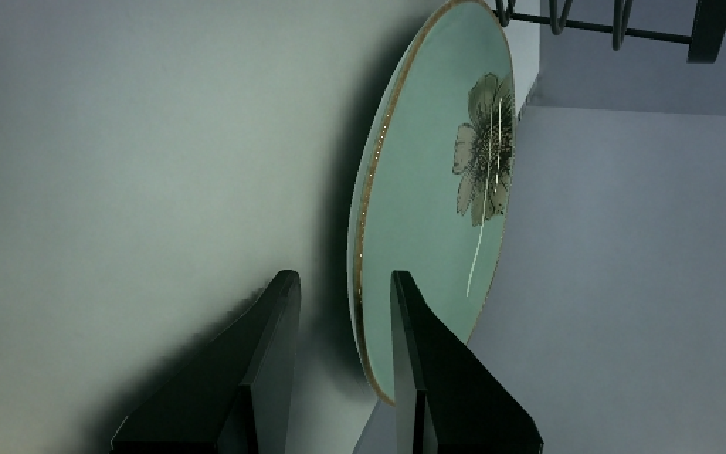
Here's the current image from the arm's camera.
- How far would I have to move to get from the spot at x=275, y=305 to the black wire dish rack at x=705, y=27 in a straight line (cm)? Answer in JSON.
- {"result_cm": 19.5}
- Work out how far the spot at x=414, y=199 is from the spot at x=472, y=67. Use cm. Answer in JSON.
- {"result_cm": 8.5}
- camera to the spot at x=414, y=199 distance pls
Use cm. Answer in JSON.
- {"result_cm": 22.7}
- Depth estimate for the spot at x=275, y=305, please. Use cm. Answer in JSON.
- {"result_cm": 14.0}
- What distance is there between the spot at x=263, y=371 and the spot at x=118, y=434 (cm)? Answer in JSON.
- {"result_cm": 3.4}
- does the spot at x=118, y=434 sit closer to the lens than the black wire dish rack at x=705, y=27 does
Answer in JSON.
- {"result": true}
